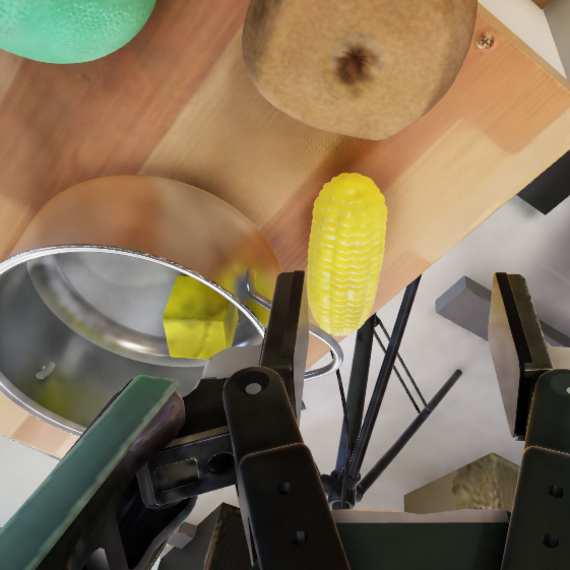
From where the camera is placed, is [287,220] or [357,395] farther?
[357,395]

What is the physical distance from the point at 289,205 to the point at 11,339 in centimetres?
14.4

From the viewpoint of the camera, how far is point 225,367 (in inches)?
6.00

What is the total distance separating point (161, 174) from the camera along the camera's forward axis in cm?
32.8

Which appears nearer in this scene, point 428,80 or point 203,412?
point 203,412

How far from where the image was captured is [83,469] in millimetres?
124

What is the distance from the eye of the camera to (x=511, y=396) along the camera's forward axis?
15.3cm

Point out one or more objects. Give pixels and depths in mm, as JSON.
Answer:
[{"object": "yellow corn", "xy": [345, 271], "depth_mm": 309}, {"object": "light stand", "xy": [341, 480], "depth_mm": 819}, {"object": "brown plush kiwi", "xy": [328, 59], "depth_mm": 217}]

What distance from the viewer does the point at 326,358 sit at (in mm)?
1297

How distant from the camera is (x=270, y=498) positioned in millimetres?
112

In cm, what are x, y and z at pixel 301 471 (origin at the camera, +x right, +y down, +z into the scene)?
(0.3, 3.0, 11.6)

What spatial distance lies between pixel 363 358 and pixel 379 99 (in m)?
0.730

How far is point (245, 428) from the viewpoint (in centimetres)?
13.0

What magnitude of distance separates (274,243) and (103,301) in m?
0.103

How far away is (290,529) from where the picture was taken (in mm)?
107

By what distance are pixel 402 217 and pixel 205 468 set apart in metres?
0.209

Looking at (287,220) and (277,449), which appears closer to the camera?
(277,449)

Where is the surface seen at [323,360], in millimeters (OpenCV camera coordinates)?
(72, 135, 1302)
